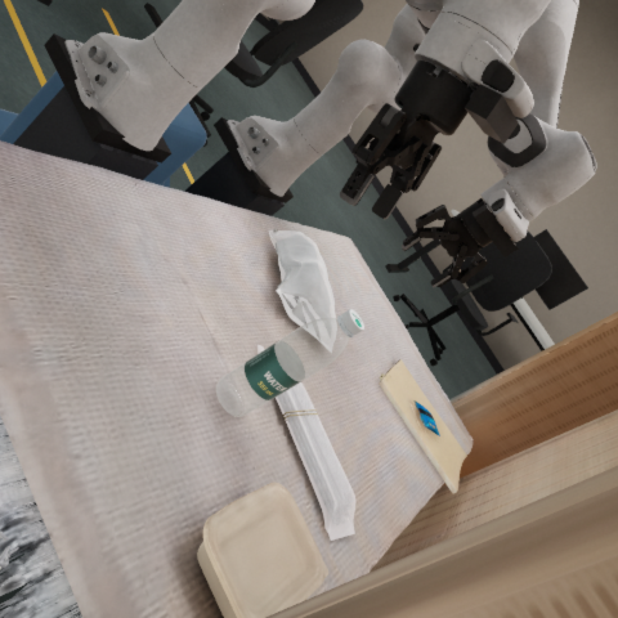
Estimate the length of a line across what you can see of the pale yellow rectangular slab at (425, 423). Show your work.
Physical size: about 28.8 cm
Edge pixels: (389, 369), (459, 474)
Size in the image = sqrt((459 - 389)^2 + (474 - 369)^2) = 126 px
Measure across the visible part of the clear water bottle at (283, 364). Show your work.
Physical size: about 6.1 cm
Edge pixels: (271, 345), (296, 384)
Size in the image = sqrt((296 - 271)^2 + (384 - 345)^2) = 46 px
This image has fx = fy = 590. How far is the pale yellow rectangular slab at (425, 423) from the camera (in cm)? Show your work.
Depth = focal length * physical size / size in the image = 590 * 28.8 / 126 = 134.9 cm
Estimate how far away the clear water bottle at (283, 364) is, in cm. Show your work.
Depth = focal length * physical size / size in the image = 590 * 6.1 / 46 = 78.2 cm
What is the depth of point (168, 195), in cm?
102.2
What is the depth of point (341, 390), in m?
1.137
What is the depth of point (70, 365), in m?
0.625
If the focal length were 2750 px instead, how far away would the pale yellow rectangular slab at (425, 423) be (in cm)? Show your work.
Depth = focal length * physical size / size in the image = 2750 * 28.8 / 126 = 628.6 cm
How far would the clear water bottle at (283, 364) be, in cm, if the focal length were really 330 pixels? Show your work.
Depth = focal length * physical size / size in the image = 330 * 6.1 / 46 = 43.8 cm
